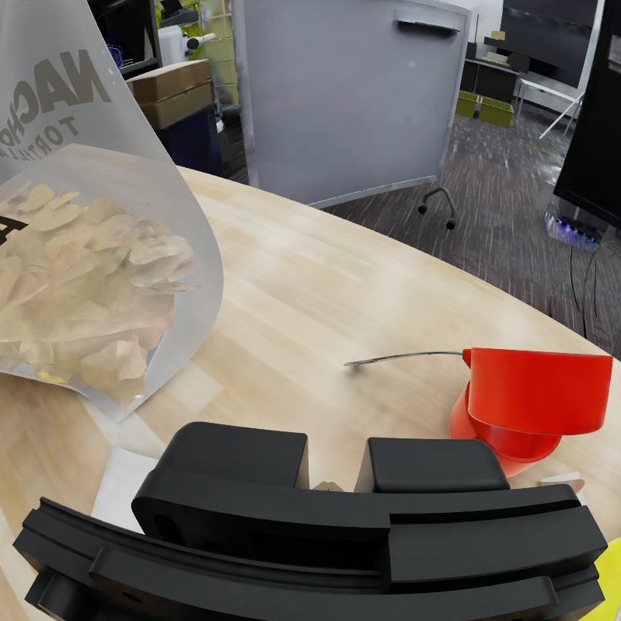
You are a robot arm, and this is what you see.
**Question:** Is the red measuring cup at 531,407 in front of the point at 556,453, as seen from the camera? Reply YES or NO.
**Answer:** YES

**Question:** Identify the one closer to the camera: the point at 511,333 or the point at 502,603.
**Answer:** the point at 502,603

**Question:** Checking: how far is the point at 440,367 from my camera right now? Answer in cm.
**Answer:** 21.4 centimetres

**Question:** Find the depth of the point at 465,585. Answer in cm.
**Answer:** 2.5 centimetres

**Question:** Give an estimate of the distance between the point at 339,438 and the red measuring cup at 531,407. Answer in cm.
**Answer:** 10.8 centimetres

**Question:** Depth of the point at 211,598 from the viewer? Answer in cm.
**Answer:** 2.2 centimetres

**Question:** So how far away from us is the point at 339,438 in this picture? Answer in cm.
**Answer:** 18.4 centimetres

